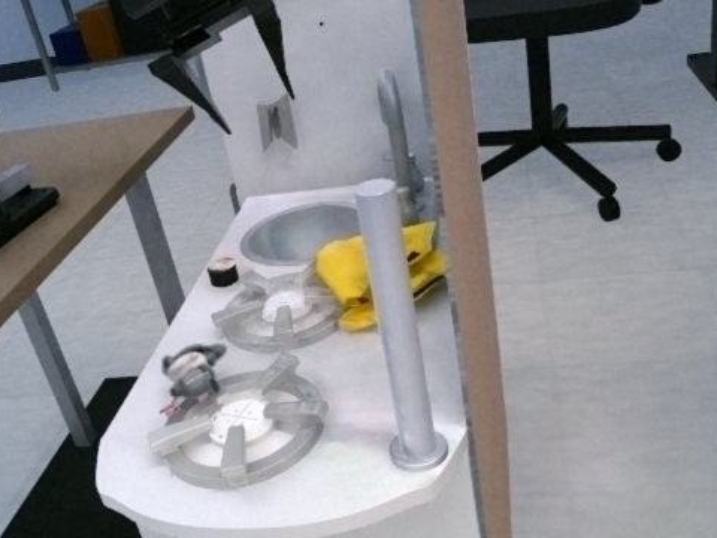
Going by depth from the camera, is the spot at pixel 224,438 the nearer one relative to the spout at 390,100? Yes.
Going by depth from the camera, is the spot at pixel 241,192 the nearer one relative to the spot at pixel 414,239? No.
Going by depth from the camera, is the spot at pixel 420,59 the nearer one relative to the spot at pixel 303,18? Yes.
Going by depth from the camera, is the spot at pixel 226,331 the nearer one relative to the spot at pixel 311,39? Yes.
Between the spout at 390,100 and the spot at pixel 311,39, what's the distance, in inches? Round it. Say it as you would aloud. Seven inches.
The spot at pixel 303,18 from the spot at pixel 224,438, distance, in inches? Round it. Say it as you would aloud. Twenty-one inches.
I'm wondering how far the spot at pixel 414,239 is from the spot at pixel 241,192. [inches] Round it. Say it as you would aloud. Thirteen inches.
